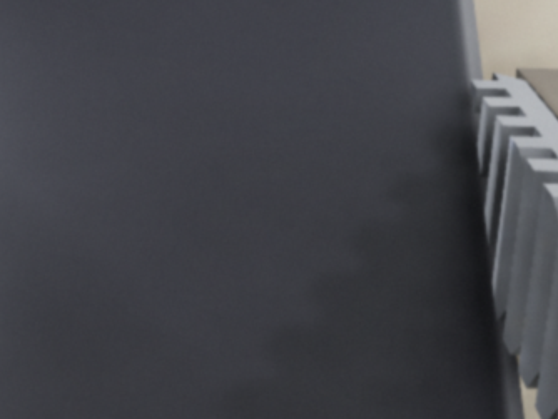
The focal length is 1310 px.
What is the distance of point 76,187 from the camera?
0.088 metres

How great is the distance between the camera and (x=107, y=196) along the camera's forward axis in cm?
8.8

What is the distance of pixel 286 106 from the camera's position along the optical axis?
9.2 centimetres

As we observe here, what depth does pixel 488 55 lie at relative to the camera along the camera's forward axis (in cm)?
13.0

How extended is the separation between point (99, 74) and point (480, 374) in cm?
3.3

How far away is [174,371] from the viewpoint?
8.2cm

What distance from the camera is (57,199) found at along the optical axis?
0.087 metres

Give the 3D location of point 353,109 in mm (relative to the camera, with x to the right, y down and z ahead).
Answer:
(5, -7, 92)

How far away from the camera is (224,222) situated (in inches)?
3.44

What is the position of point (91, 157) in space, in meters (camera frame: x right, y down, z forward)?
(-0.013, -0.004, 0.089)

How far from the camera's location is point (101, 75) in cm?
9.2

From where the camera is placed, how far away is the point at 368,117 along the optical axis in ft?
0.302

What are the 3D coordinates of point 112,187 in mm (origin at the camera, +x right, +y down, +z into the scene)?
(-11, -1, 88)
